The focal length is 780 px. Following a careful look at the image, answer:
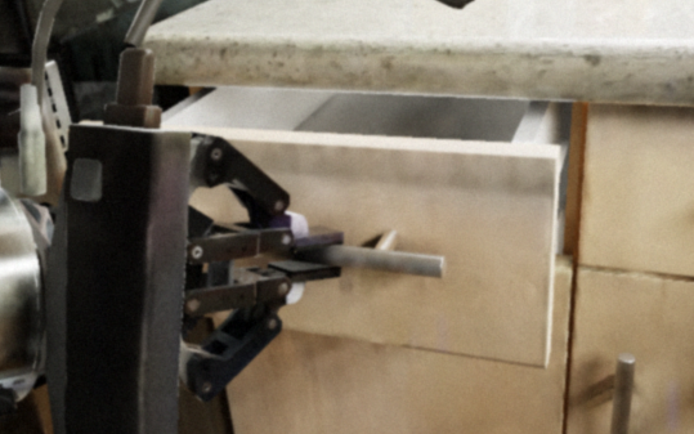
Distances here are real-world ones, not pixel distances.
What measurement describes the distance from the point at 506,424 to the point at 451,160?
0.305 meters

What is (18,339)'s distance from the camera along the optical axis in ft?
0.903

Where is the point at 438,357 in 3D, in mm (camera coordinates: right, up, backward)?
(73, -112, -621)

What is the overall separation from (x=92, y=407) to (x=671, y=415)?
0.456 m

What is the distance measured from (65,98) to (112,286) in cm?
29.4

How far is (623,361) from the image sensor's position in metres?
0.524

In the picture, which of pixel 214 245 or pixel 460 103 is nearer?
pixel 214 245

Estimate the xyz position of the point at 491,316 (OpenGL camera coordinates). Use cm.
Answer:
(8.1, -5.6, -44.0)

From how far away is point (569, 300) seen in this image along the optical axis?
0.562m

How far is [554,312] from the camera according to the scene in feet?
1.857

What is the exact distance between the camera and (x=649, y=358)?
556 mm

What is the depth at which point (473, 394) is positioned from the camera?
24.63 inches

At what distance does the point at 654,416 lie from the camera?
576 millimetres

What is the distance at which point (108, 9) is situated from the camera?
1.744 feet

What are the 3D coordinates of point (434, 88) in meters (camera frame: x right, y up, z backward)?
(0.054, 0.080, -0.486)

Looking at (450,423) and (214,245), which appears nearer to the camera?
(214,245)

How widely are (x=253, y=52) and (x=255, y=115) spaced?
142 mm

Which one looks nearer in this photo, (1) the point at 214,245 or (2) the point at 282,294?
(1) the point at 214,245

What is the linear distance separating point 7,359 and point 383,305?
0.237 metres

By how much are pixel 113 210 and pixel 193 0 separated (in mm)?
426

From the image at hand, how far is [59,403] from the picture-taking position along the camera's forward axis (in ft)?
0.875

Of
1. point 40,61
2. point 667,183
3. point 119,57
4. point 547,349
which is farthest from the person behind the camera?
point 119,57

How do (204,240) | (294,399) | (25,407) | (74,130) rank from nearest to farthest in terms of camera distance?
(74,130) → (204,240) → (25,407) → (294,399)
